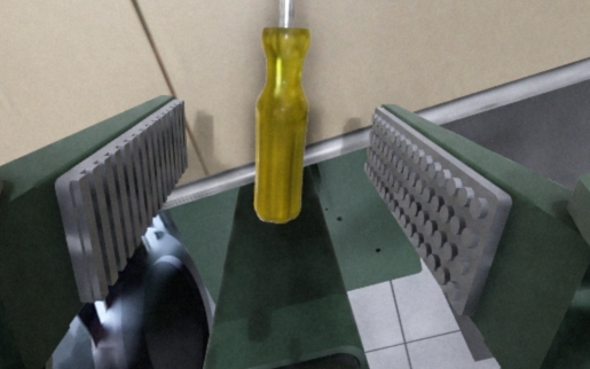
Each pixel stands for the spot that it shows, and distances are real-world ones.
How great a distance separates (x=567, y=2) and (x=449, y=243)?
15.3 cm

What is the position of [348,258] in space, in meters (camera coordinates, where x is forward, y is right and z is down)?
(0.907, 0.132, 0.185)

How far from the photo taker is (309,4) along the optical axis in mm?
152

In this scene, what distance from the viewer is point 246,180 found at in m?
0.181

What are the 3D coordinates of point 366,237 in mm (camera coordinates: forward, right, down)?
(887, 170, 130)

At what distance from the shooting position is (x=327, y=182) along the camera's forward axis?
825 millimetres

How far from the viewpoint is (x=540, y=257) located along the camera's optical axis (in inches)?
1.85

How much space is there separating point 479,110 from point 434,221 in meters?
0.127

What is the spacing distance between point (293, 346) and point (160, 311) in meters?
0.586

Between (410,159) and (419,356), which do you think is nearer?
(410,159)

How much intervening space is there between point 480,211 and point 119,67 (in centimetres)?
15.5

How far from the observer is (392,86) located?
16.7 cm

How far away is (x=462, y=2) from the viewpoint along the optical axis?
0.156 meters

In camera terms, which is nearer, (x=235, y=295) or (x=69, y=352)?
(x=235, y=295)

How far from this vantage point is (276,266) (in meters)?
0.415

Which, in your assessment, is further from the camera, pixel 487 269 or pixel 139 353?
pixel 139 353

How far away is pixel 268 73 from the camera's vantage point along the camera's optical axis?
0.147 meters
